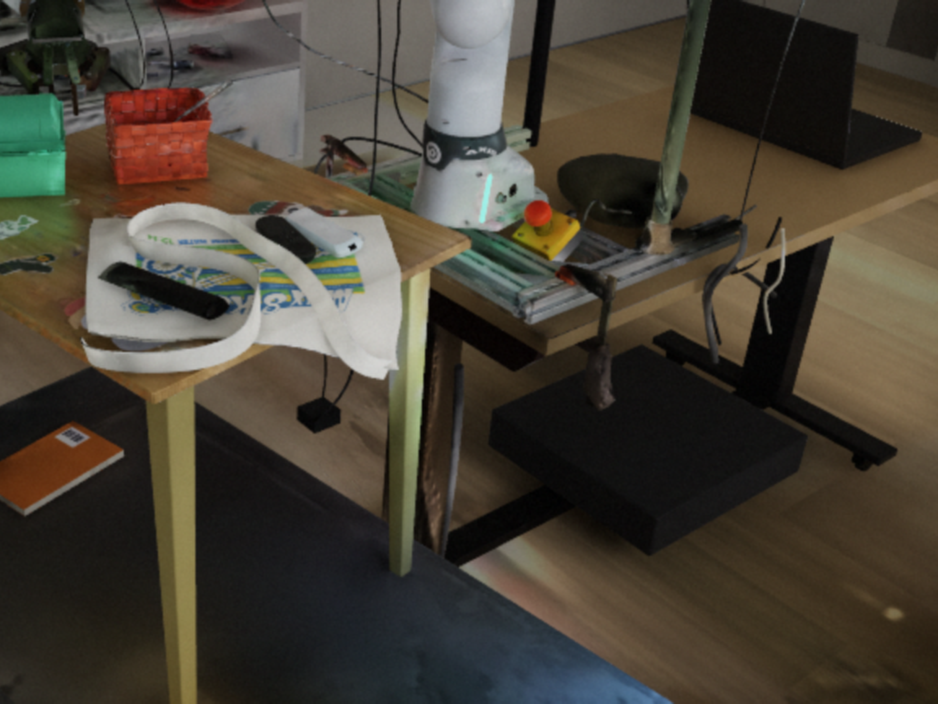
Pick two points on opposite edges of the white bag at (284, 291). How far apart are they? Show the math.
Actual size ≈ 34.3 cm
Edges: (86, 286), (400, 294)
Apparent size = √((400 - 86)² + (294 - 286)²) = 314 px
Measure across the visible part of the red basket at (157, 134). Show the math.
Actual size ≈ 13.1 cm
Edges: (105, 138), (208, 131)
Apparent size = √((208 - 105)² + (138 - 131)²) = 103 px
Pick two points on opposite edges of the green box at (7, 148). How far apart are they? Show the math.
Actual size ≈ 12.4 cm
Edges: (5, 96), (9, 196)
Apparent size = √((9 - 5)² + (196 - 96)²) = 100 px
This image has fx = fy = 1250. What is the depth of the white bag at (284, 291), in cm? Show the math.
Depth = focal length · actual size / apparent size = 1250 · 34.3 / 314 = 136.5 cm
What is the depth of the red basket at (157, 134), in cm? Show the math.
Depth = focal length · actual size / apparent size = 1250 · 13.1 / 103 = 159.0 cm
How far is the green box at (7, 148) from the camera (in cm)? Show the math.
Depth = focal length · actual size / apparent size = 1250 · 12.4 / 100 = 155.0 cm
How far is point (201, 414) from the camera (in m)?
2.113
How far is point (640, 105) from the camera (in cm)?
254.9
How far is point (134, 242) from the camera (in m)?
1.428
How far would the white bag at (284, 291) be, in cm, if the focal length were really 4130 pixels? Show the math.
Depth = focal length · actual size / apparent size = 4130 · 34.3 / 314 = 451.1 cm
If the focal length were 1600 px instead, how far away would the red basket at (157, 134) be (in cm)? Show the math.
Depth = focal length · actual size / apparent size = 1600 · 13.1 / 103 = 203.5 cm
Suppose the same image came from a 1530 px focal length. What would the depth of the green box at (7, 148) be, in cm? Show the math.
Depth = focal length · actual size / apparent size = 1530 · 12.4 / 100 = 189.7 cm
